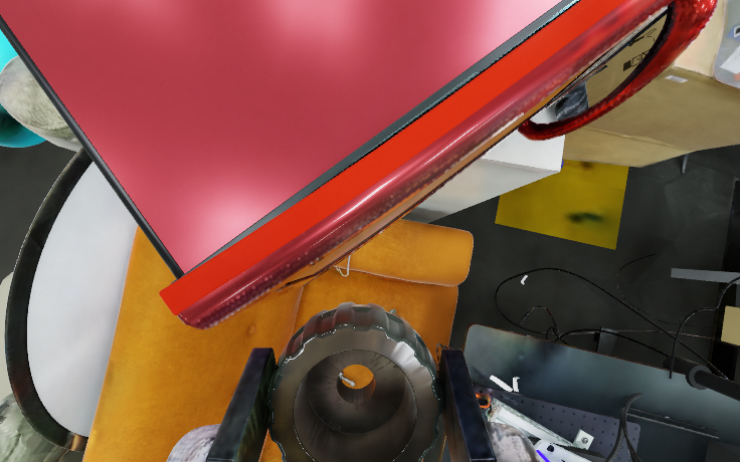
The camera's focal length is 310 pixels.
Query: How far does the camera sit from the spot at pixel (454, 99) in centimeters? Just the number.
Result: 15.9
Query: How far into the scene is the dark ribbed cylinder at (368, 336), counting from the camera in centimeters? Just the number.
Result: 10.0
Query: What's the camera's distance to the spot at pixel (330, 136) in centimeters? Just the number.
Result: 16.0
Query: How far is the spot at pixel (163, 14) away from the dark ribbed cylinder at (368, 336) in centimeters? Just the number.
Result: 20.0
